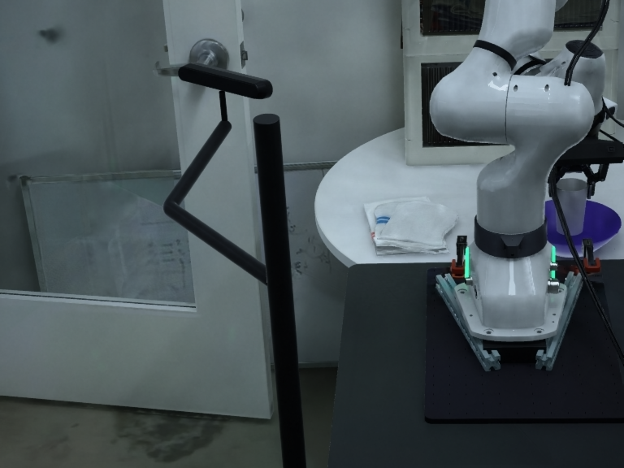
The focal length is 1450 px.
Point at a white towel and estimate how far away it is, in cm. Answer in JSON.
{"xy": [422, 218], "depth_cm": 301.5}
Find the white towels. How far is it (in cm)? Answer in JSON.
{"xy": [401, 247], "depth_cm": 294.3}
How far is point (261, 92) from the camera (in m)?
2.25
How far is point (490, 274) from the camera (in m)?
2.33
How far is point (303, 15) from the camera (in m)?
3.50
